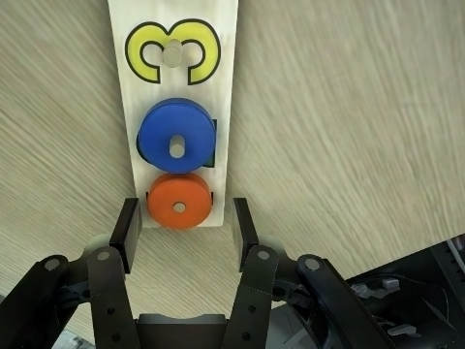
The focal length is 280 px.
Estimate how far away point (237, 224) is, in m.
0.14
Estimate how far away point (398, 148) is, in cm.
16.6
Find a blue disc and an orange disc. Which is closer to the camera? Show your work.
Blue disc: at (158, 125), depth ≈ 13.0 cm
Orange disc: at (163, 206), depth ≈ 15.6 cm
Comparison: 13.0 < 15.6
Closer: blue disc
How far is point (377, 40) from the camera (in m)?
0.13
